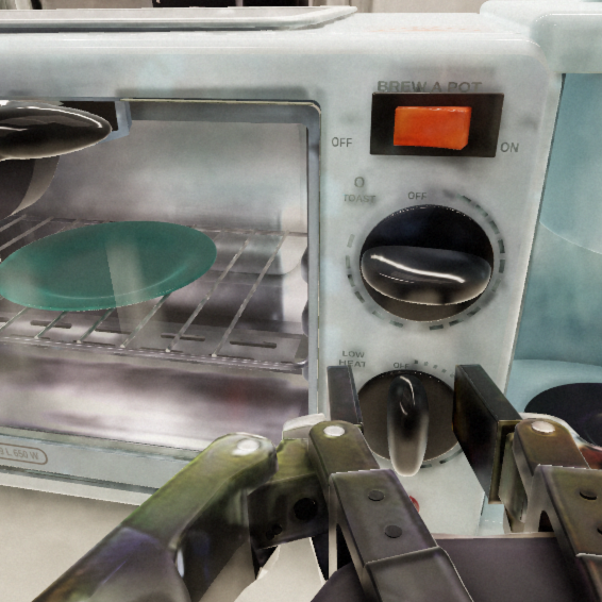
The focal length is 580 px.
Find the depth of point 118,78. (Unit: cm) About 15.6 centimeters
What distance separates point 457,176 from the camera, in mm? About 151 millimeters
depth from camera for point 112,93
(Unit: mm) About 158 millimeters
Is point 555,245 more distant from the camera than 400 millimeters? No
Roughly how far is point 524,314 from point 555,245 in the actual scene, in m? About 0.038 meters
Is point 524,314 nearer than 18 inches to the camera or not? Yes
